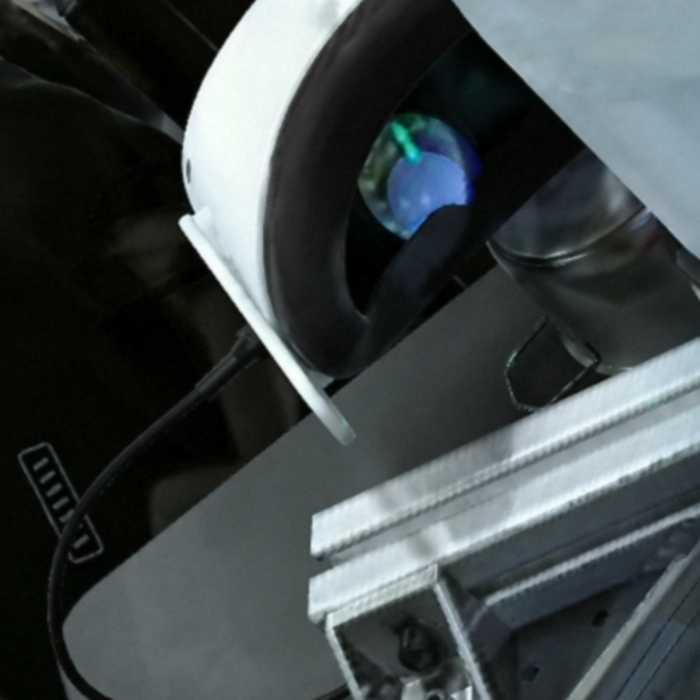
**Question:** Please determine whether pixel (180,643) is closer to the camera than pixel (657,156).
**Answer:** No

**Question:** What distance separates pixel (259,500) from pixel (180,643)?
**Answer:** 5cm

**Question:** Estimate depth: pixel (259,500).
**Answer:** 127cm

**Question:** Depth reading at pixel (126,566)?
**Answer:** 129cm

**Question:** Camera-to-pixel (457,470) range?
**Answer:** 113cm

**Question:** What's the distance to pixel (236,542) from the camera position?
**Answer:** 126cm

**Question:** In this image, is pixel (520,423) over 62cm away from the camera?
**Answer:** Yes

